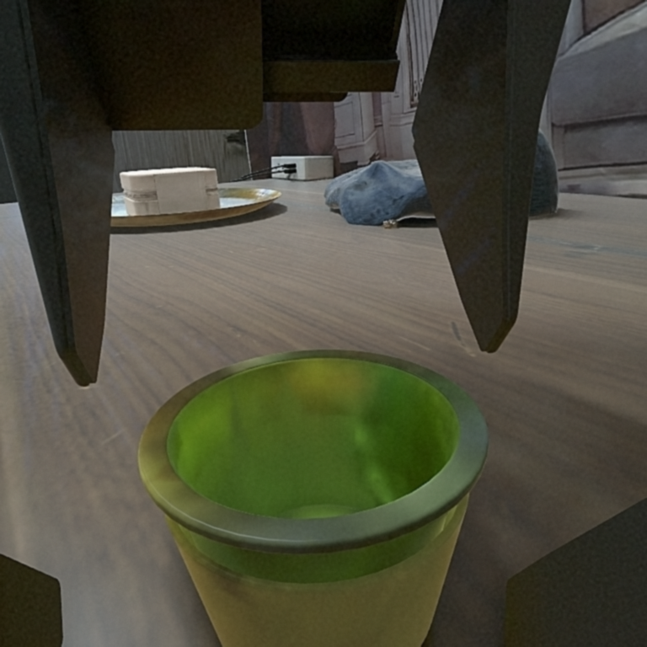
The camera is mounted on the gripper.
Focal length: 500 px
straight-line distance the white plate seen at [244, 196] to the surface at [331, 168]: 359 millimetres
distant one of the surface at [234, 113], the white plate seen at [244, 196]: the white plate seen at [244, 196]
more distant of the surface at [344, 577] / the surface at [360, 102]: the surface at [360, 102]
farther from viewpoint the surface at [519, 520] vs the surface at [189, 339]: the surface at [189, 339]
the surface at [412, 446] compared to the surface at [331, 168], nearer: the surface at [412, 446]
